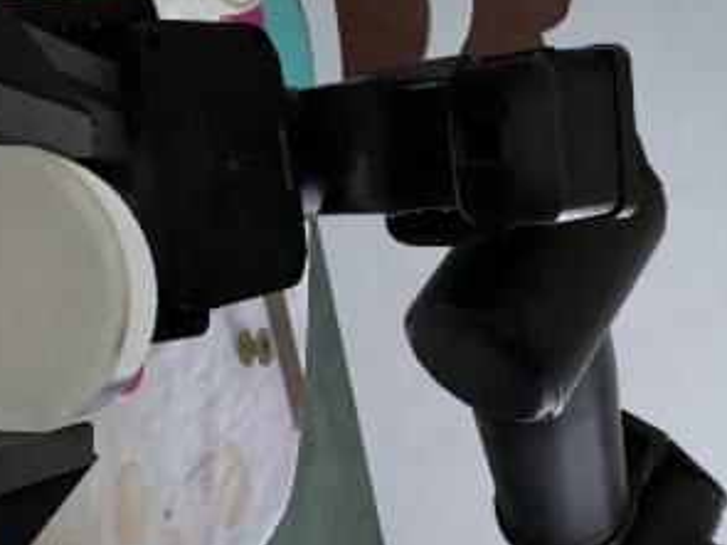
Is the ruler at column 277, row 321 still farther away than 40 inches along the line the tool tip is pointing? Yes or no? No
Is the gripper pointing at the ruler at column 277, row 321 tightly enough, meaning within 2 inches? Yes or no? No
